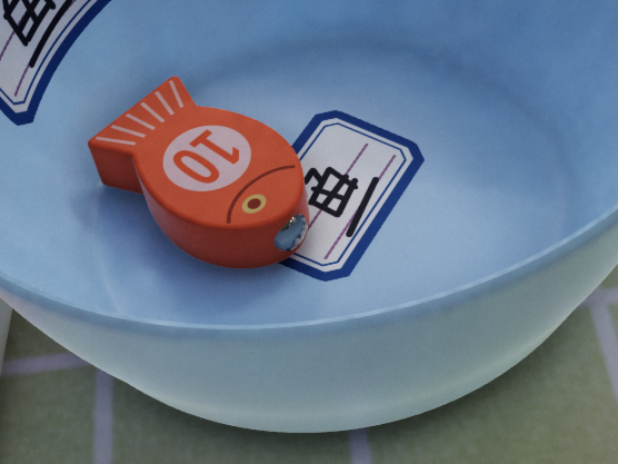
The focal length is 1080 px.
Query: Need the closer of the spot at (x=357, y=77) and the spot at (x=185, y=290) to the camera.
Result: The spot at (x=185, y=290)
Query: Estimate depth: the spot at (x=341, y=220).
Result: 18.2 centimetres
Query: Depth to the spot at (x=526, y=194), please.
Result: 18.2 centimetres
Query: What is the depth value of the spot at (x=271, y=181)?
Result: 17.4 centimetres
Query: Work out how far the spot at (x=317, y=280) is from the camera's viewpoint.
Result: 17.5 centimetres
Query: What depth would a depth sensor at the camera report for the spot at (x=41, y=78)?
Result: 18.7 centimetres
